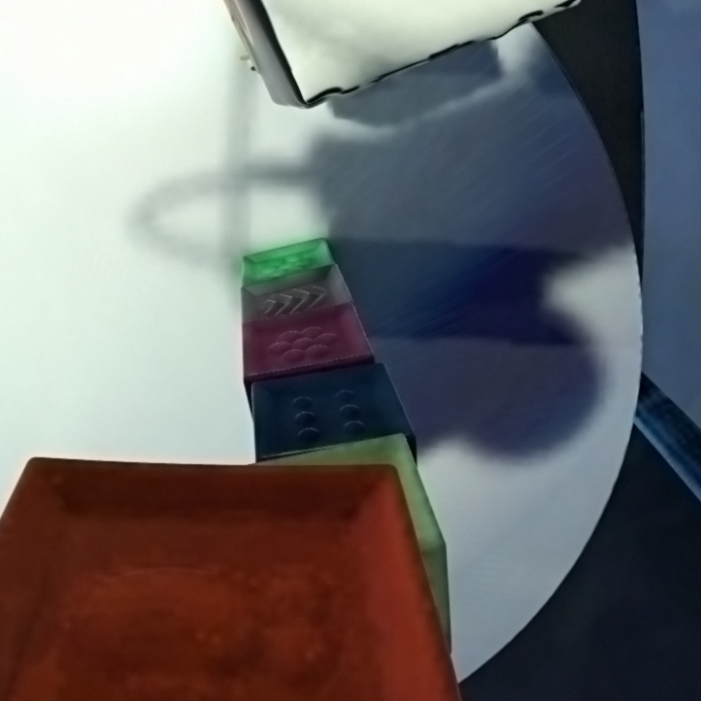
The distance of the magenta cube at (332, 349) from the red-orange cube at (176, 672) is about 21.7 cm.
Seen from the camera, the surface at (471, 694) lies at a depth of 90.3 cm.
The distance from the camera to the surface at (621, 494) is 123.7 cm.
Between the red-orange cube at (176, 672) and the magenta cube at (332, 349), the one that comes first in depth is the red-orange cube.
